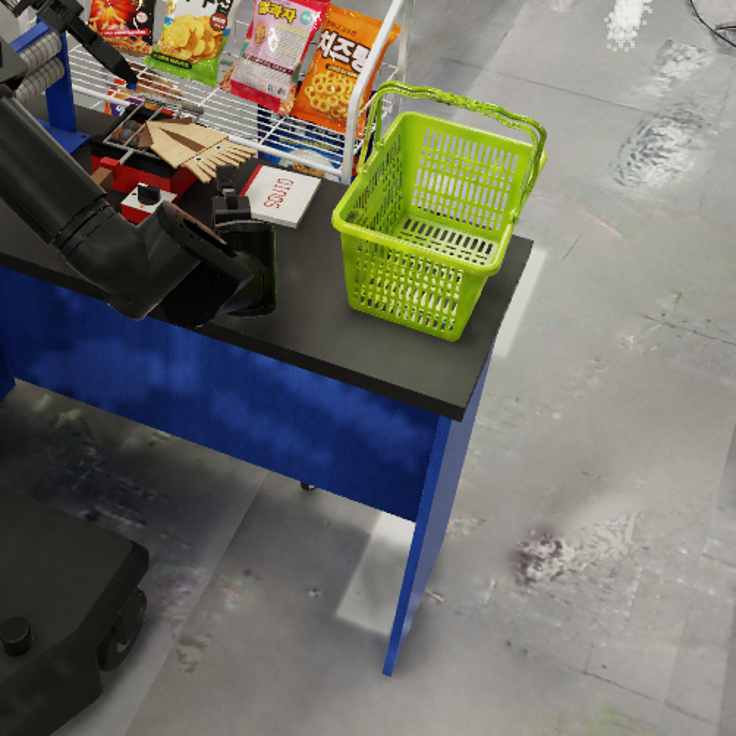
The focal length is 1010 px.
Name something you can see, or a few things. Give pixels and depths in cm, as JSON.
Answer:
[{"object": "grill", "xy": [110, 169], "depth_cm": 163.2}, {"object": "green shopping basket", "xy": [475, 276], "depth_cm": 142.9}, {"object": "shrimp snack bag", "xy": [116, 8], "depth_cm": 201.4}, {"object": "squid", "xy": [203, 151], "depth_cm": 165.4}, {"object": "green chip snack bag", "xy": [195, 24], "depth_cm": 198.5}, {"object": "white box", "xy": [274, 198], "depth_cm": 175.5}]

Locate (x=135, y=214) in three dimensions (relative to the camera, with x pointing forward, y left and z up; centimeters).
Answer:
(167.4, 38.6, 25.5)

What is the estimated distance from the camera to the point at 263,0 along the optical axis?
76.63 inches

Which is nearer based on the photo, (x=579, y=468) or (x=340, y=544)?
(x=340, y=544)

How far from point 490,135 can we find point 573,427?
1.23 metres

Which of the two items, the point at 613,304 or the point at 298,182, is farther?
the point at 613,304

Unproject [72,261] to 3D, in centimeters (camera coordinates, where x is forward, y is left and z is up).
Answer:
(105.6, 30.9, 11.2)

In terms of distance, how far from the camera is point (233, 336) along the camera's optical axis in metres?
1.54

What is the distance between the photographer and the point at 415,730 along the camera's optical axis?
206.6 cm

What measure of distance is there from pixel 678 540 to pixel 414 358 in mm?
1241

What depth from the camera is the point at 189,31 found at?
1.99 metres

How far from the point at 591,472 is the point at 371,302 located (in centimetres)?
123.4

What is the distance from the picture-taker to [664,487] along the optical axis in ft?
8.48

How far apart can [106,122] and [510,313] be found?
4.813 feet

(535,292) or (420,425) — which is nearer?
(420,425)

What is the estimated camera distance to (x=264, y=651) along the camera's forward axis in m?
2.15

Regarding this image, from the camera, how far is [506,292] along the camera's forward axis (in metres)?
1.66

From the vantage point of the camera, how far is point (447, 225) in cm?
175.7
